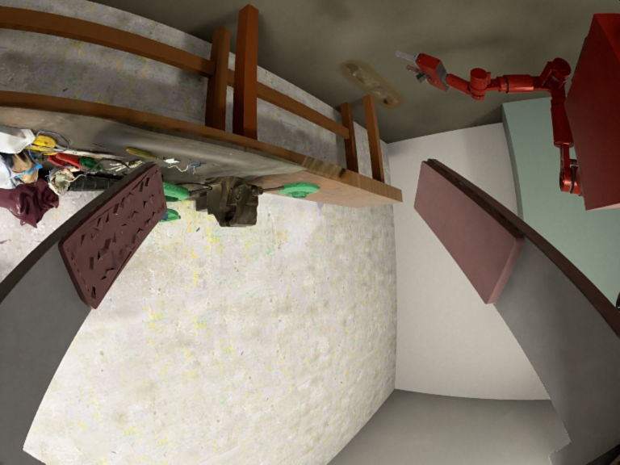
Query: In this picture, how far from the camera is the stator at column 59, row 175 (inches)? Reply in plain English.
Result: It's about 21.3 inches away.
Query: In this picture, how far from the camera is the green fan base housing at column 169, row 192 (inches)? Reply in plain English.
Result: It's about 28.9 inches away.
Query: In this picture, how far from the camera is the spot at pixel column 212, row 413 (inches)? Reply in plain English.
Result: It's about 39.4 inches away.
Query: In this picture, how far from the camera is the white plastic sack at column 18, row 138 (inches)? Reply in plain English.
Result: It's about 11.9 inches away.
